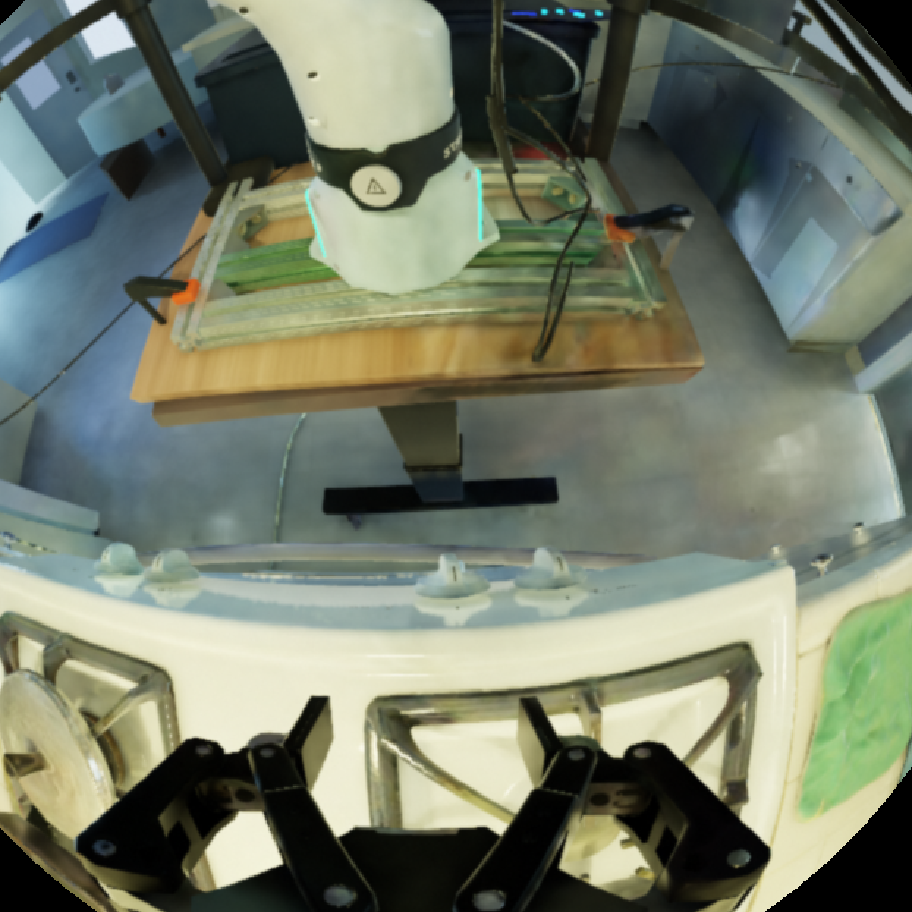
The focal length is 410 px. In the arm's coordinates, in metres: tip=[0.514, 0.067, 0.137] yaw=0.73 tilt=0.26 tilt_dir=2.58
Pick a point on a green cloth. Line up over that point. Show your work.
Green cloth: pixel (843, 628)
Going straight down, the gripper lands at: (436, 668)
Offset right in the image ≈ 0.320 m
Offset up in the image ≈ -0.030 m (as if seen from straight overhead; perspective puts the point's pixel above the landing spot)
Image right, in the arm's axes = (cos(yaw), sin(yaw)) = (cos(0.73), sin(0.73)) = (0.745, 0.667)
Image up, in the arm's axes = (-sin(yaw), cos(yaw)) = (-0.667, 0.745)
Move = offset right × image right + offset up × image up = 0.320 × (0.745, 0.667) + (-0.030) × (-0.667, 0.745) = (0.258, 0.191) m
New position = tip + move = (0.514, 0.067) + (0.258, 0.191) = (0.772, 0.258) m
Distance to move = √(0.258² + 0.191²) = 0.321 m
Lined up before the move (within 0.02 m)? 0.321 ≥ 0.02, so no
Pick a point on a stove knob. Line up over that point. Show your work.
Stove knob: pixel (450, 572)
Going straight down, the gripper lands at: (436, 668)
Offset right in the image ≈ 0.008 m
Offset up in the image ≈ 0.060 m
Image right, in the arm's axes = (cos(yaw), sin(yaw)) = (cos(0.73), sin(0.73)) = (0.745, 0.667)
Image up, in the arm's axes = (-sin(yaw), cos(yaw)) = (-0.667, 0.745)
Move = offset right × image right + offset up × image up = 0.008 × (0.745, 0.667) + 0.060 × (-0.667, 0.745) = (-0.034, 0.050) m
New position = tip + move = (0.514, 0.067) + (-0.034, 0.050) = (0.480, 0.117) m
Distance to move = √((-0.034)² + 0.050²) = 0.060 m
Lined up before the move (within 0.02 m)? 0.060 ≥ 0.02, so no
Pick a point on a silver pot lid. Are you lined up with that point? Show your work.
Silver pot lid: pixel (63, 701)
Going straight down, the gripper lands at: (436, 668)
Offset right in the image ≈ -0.270 m
Offset up in the image ≈ -0.074 m
Image right, in the arm's axes = (cos(yaw), sin(yaw)) = (cos(0.73), sin(0.73)) = (0.745, 0.667)
Image up, in the arm's axes = (-sin(yaw), cos(yaw)) = (-0.667, 0.745)
Move = offset right × image right + offset up × image up = -0.270 × (0.745, 0.667) + (-0.074) × (-0.667, 0.745) = (-0.152, -0.235) m
New position = tip + move = (0.514, 0.067) + (-0.152, -0.235) = (0.362, -0.168) m
Distance to move = √((-0.152)² + (-0.235)²) = 0.280 m
Lined up (within 0.02 m)? 0.280 ≥ 0.02, so no
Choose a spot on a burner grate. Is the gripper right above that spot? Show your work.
Burner grate: pixel (384, 798)
Going straight down, the gripper lands at: (436, 668)
Offset right in the image ≈ -0.030 m
Offset up in the image ≈ -0.091 m
Image right, in the arm's axes = (cos(yaw), sin(yaw)) = (cos(0.73), sin(0.73)) = (0.745, 0.667)
Image up, in the arm's axes = (-sin(yaw), cos(yaw)) = (-0.667, 0.745)
Move = offset right × image right + offset up × image up = -0.030 × (0.745, 0.667) + (-0.091) × (-0.667, 0.745) = (0.038, -0.088) m
New position = tip + move = (0.514, 0.067) + (0.038, -0.088) = (0.552, -0.021) m
Distance to move = √(0.038² + (-0.088)²) = 0.096 m
Lined up (within 0.02 m)? 0.096 ≥ 0.02, so no
